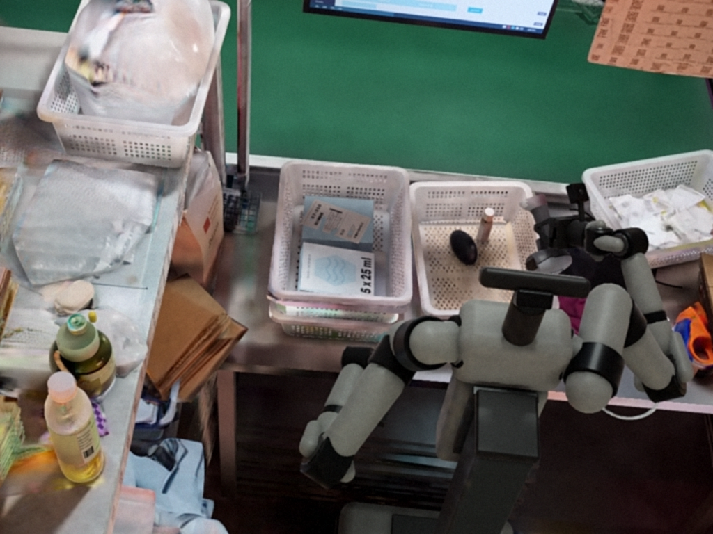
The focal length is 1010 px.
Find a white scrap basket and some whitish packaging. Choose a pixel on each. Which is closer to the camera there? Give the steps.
White scrap basket: at (597, 208), depth ≈ 261.9 cm
Whitish packaging: at (113, 204), depth ≈ 192.0 cm
Comparison: 192.0 < 261.9
Closer to the camera: whitish packaging
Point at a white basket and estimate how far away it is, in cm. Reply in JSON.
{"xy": [419, 238], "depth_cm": 236.7}
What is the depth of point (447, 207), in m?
2.526
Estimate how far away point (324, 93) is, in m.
2.902
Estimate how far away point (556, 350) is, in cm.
173.2
